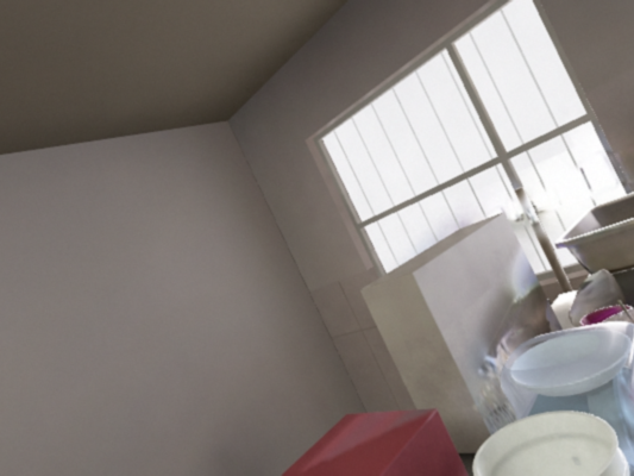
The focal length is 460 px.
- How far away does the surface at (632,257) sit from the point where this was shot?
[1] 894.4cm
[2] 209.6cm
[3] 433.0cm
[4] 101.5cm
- 4
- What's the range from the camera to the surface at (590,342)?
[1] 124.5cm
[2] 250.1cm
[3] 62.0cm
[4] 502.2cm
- 3
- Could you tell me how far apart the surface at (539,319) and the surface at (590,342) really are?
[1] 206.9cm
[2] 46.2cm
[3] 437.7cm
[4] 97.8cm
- 2
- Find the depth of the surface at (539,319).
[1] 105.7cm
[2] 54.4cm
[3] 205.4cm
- 1
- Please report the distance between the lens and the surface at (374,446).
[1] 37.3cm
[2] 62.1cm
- 2
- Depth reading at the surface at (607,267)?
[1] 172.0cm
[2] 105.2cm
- 2
